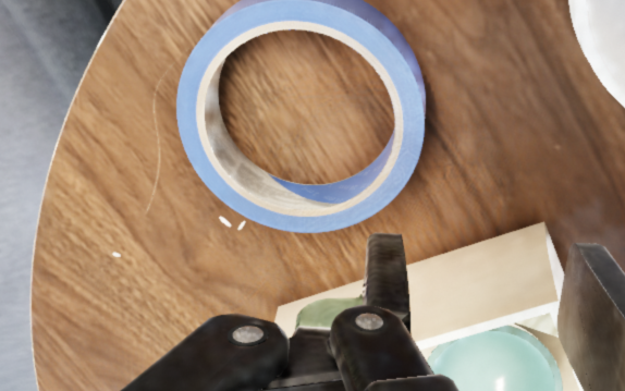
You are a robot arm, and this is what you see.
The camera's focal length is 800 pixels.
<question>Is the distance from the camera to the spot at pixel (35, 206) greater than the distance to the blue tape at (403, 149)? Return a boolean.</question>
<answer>true</answer>
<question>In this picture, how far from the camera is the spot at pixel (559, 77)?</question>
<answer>Roughly 319 mm.</answer>
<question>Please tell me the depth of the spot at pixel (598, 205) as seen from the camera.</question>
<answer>Looks like 342 mm.</answer>
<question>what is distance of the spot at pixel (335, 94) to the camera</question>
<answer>It's about 336 mm away.</answer>
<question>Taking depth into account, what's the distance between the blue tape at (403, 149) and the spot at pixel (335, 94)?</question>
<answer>About 40 mm apart.</answer>
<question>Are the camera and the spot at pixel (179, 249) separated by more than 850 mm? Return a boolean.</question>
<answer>false</answer>
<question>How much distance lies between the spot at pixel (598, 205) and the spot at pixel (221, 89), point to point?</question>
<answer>roughly 169 mm</answer>
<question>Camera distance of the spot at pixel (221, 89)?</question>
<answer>Maybe 342 mm.</answer>
